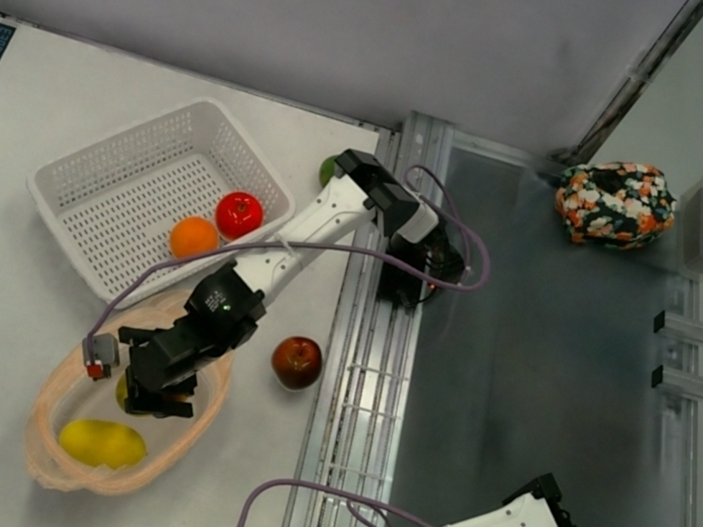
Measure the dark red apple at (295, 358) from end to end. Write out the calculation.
True size ≈ 7.9 cm
Endpoints: (285, 338), (310, 386)
Size in pixels = √((310 - 285)² + (386 - 338)²) = 54 px
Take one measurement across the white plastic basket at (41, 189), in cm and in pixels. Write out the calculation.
True size ≈ 35.5 cm
Endpoints: (56, 239), (263, 152)
Size in pixels = √((263 - 56)² + (239 - 152)²) = 225 px
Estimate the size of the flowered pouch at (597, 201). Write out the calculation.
True size ≈ 19.6 cm
Endpoints: (556, 194), (673, 214)
Size in pixels = √((673 - 556)² + (214 - 194)²) = 119 px
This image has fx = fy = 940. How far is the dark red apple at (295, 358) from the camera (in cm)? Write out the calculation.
Distance = focal length · true size / size in pixels = 940 · 7.9 / 54 = 137.5 cm
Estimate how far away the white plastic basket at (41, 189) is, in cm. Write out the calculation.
Distance = focal length · true size / size in pixels = 940 · 35.5 / 225 = 148.3 cm
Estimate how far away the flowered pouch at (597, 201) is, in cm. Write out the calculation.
Distance = focal length · true size / size in pixels = 940 · 19.6 / 119 = 154.8 cm
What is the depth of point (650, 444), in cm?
147.9
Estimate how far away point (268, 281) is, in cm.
110.8
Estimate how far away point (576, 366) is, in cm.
152.0
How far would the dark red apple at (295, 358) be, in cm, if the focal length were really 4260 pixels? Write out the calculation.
Distance = focal length · true size / size in pixels = 4260 · 7.9 / 54 = 623.2 cm
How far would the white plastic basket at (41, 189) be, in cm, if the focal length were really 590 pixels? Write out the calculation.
Distance = focal length · true size / size in pixels = 590 · 35.5 / 225 = 93.1 cm
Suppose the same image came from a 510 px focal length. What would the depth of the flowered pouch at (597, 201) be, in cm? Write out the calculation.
Distance = focal length · true size / size in pixels = 510 · 19.6 / 119 = 84.0 cm
